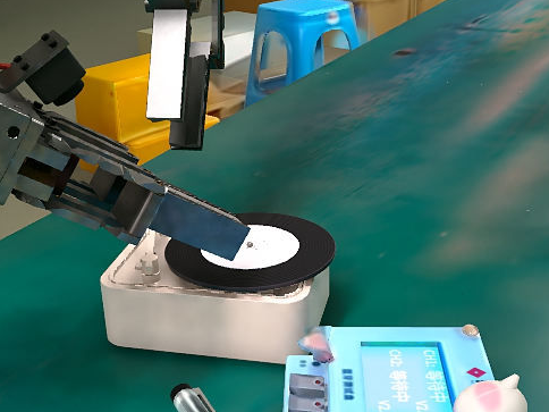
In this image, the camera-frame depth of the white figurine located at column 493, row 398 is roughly 33.1 centimetres.
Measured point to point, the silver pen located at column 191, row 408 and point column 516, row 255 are 34.2 centimetres apart.
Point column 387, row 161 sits 78.6 centimetres from the camera.
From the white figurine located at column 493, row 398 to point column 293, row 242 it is 20.8 centimetres.
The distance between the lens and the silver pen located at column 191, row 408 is 33.4 centimetres.
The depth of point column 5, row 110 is 34.1 centimetres.
